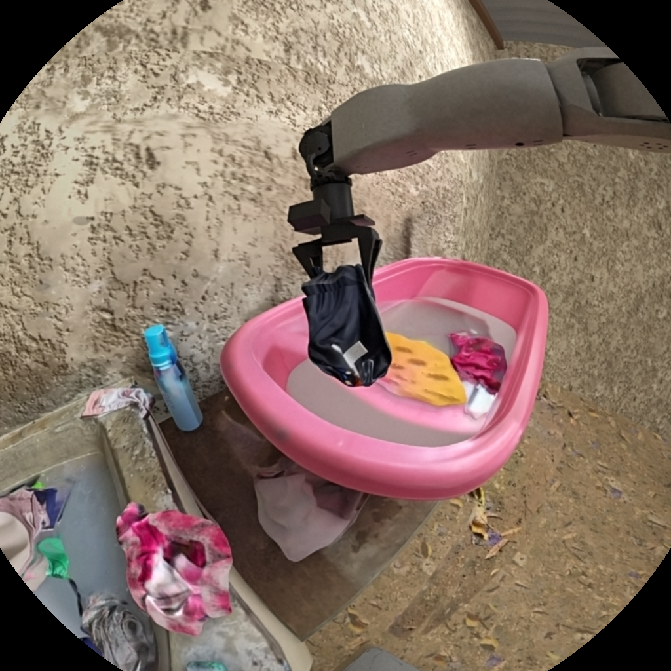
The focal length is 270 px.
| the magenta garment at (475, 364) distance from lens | 495 millimeters |
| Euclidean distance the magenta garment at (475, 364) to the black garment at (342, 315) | 333 millimeters |
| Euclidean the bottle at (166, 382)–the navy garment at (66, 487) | 275 millimeters |
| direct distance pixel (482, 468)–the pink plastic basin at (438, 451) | 46 millimeters |
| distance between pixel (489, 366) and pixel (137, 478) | 606 millimeters |
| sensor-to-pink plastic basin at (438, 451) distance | 218 millimeters |
